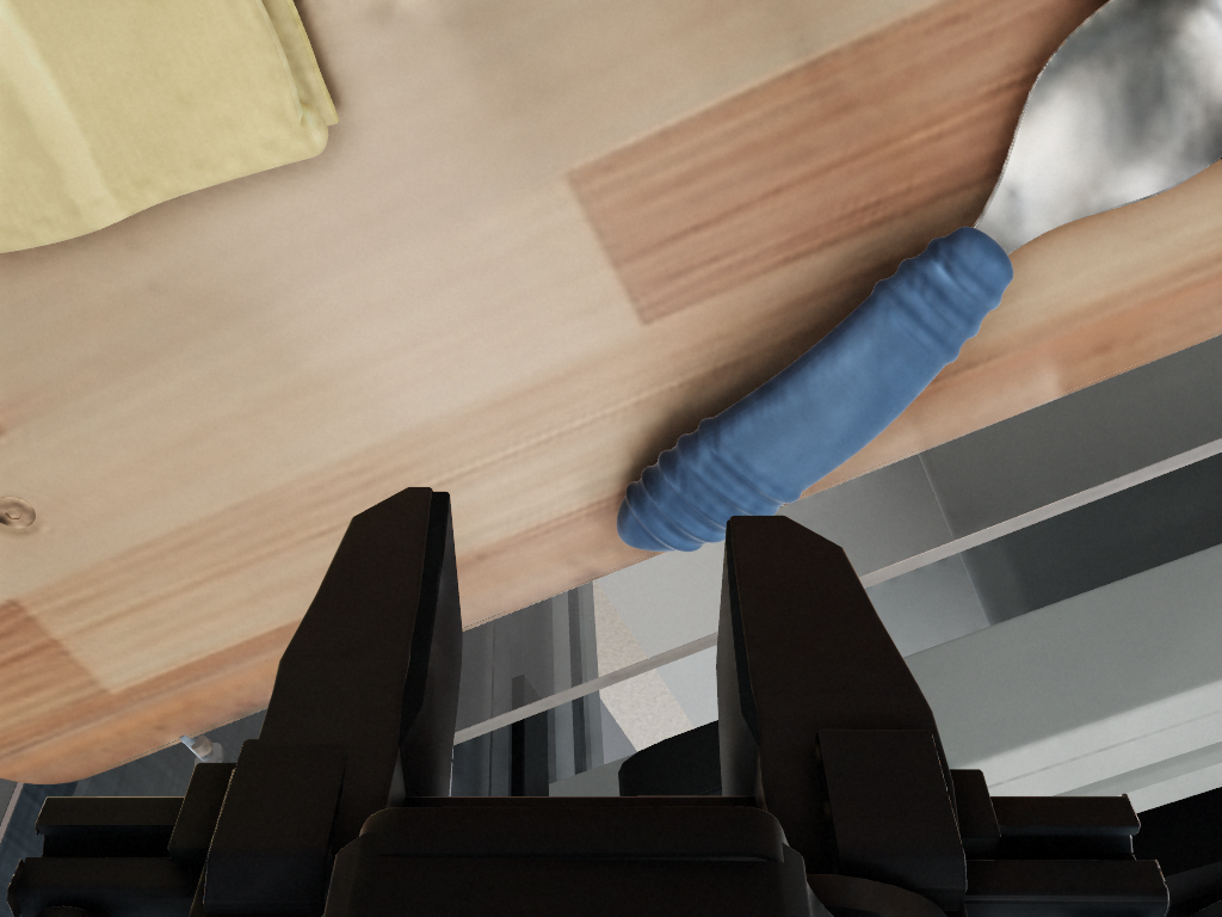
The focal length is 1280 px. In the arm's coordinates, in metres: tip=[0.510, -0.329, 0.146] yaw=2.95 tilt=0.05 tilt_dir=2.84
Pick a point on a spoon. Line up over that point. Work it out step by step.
Spoon: at (1152, 117)
Going straight down, the gripper lands at: (571, 275)
Error right in the image ≈ 0.089 m
Error up in the image ≈ 0.026 m
Image right, in the arm's axes = (cos(yaw), sin(yaw)) = (cos(2.95), sin(2.95)) = (-0.982, 0.190)
Image up, in the arm's axes = (-sin(yaw), cos(yaw)) = (-0.190, -0.982)
Move = error right × image right + error up × image up = 0.089 × (-0.982, 0.190) + 0.026 × (-0.190, -0.982) = (-0.092, -0.009) m
New position = tip + move = (0.510, -0.329) + (-0.092, -0.009) = (0.418, -0.338) m
Distance to move = √((-0.092)² + (-0.009)²) = 0.092 m
Lined up to begin with (within 0.02 m)? 0.092 ≥ 0.02, so no
